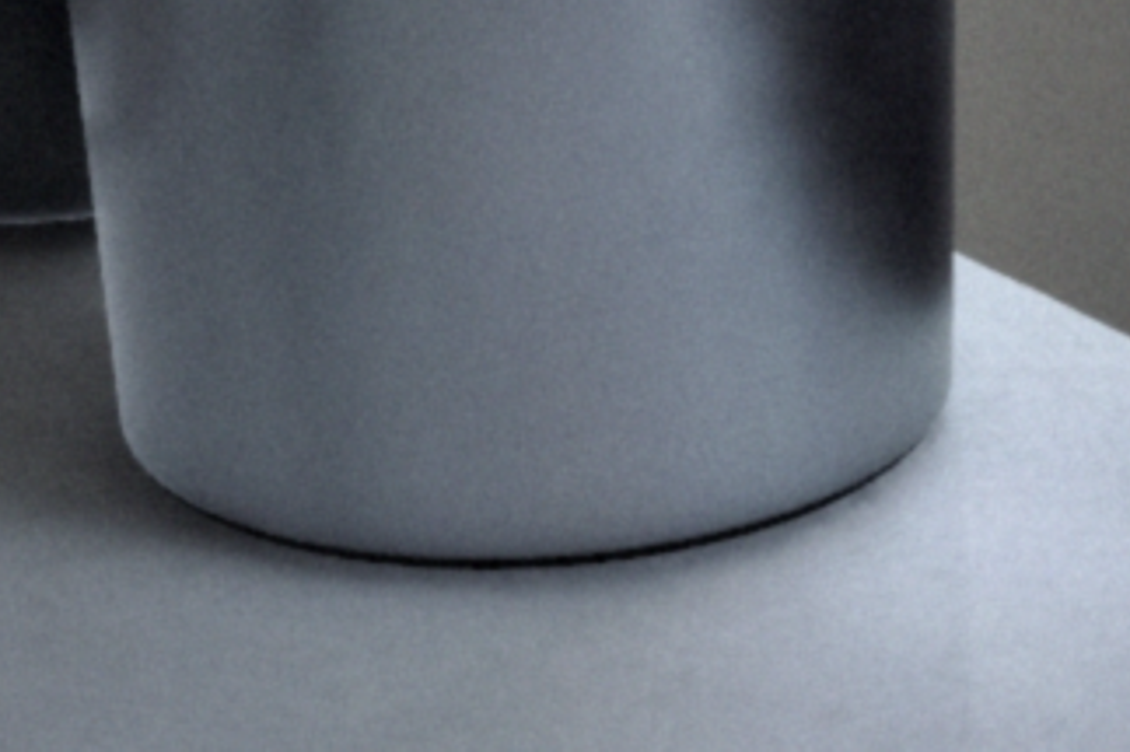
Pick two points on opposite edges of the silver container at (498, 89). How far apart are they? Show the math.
Actual size ≈ 14.4 cm
Opposite edges: (77, 68), (954, 20)
Size in the image = √((954 - 77)² + (68 - 20)²) = 878 px
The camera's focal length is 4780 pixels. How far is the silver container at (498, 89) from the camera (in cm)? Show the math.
Distance = focal length × actual size / size in the image = 4780 × 14.4 / 878 = 78.4 cm
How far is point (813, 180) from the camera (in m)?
0.761
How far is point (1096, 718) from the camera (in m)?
0.710
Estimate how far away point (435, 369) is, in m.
0.756
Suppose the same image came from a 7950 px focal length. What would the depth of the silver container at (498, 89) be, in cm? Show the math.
Distance = focal length × actual size / size in the image = 7950 × 14.4 / 878 = 130.4 cm
